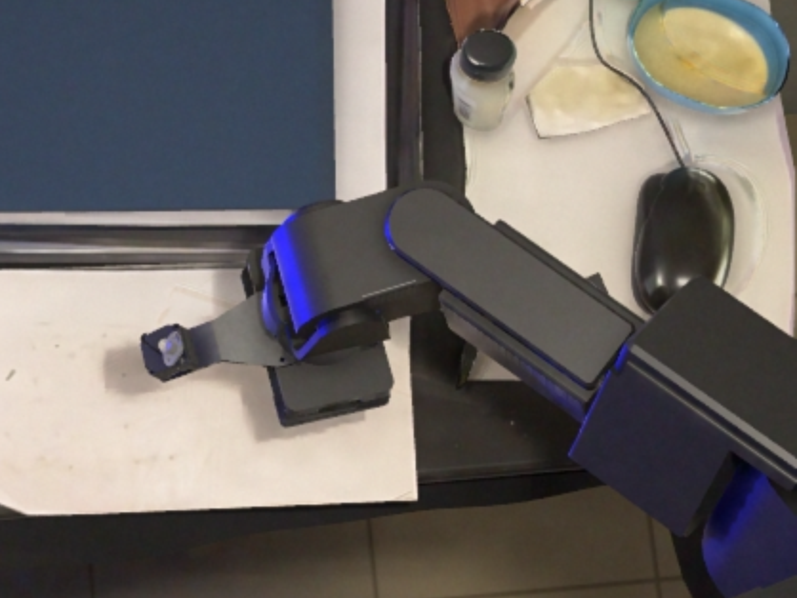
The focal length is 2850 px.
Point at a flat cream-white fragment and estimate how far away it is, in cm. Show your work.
Position in the image: (597, 92)
Opposite edges: (530, 112), (630, 82)
Size in the image = sqrt((630 - 530)^2 + (112 - 82)^2) = 104 px
True size ≈ 7.0 cm
Depth = focal length * true size / size in the image = 2850 * 7.0 / 104 = 191.8 cm
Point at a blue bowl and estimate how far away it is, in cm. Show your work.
Position in the image: (698, 23)
Opposite edges: (631, 25), (787, 77)
Size in the image = sqrt((787 - 631)^2 + (77 - 25)^2) = 164 px
True size ≈ 10.8 cm
Depth = focal length * true size / size in the image = 2850 * 10.8 / 164 = 187.7 cm
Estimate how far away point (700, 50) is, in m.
1.88
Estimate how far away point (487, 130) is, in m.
1.87
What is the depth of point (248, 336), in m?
1.65
